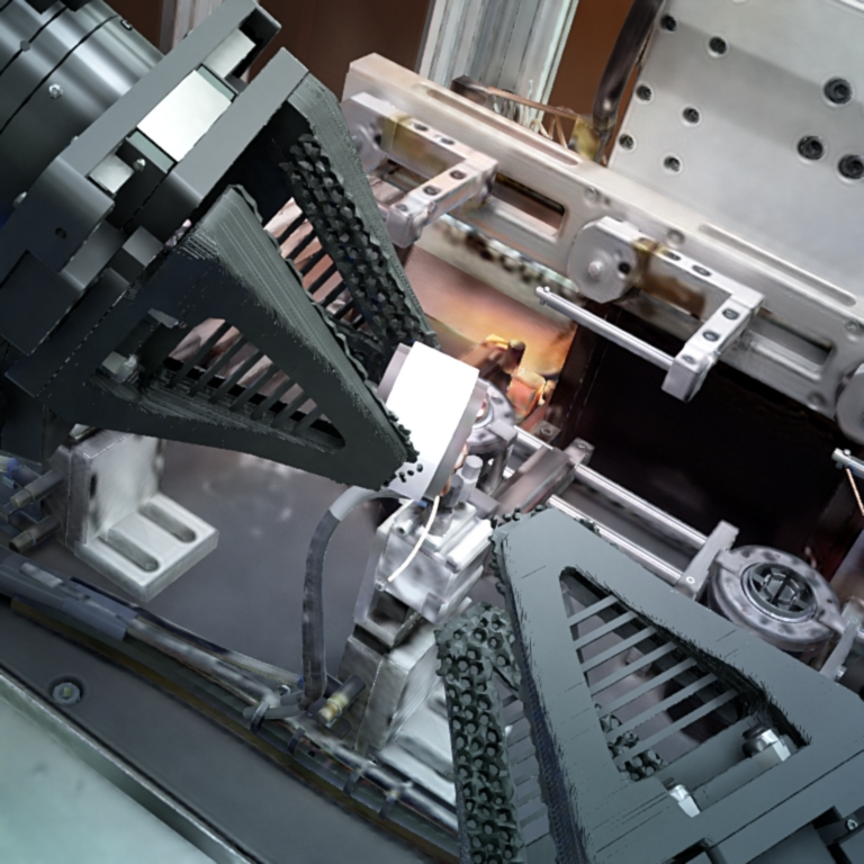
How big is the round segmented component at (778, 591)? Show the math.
Physical span ≈ 3.6 cm
Edge pixels: (747, 570), (812, 614)
Span in the image = √((812 − 747)² + (614 − 570)²) = 78 px
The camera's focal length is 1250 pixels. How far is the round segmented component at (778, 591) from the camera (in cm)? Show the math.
Depth = focal length × physical span ÷ span in the image = 1250 × 3.6 ÷ 78 = 57.7 cm
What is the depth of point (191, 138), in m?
0.257
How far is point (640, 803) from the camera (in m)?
0.228
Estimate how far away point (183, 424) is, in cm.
28.4
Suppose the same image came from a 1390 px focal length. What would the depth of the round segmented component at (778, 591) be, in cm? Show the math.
Depth = focal length × physical span ÷ span in the image = 1390 × 3.6 ÷ 78 = 64.2 cm
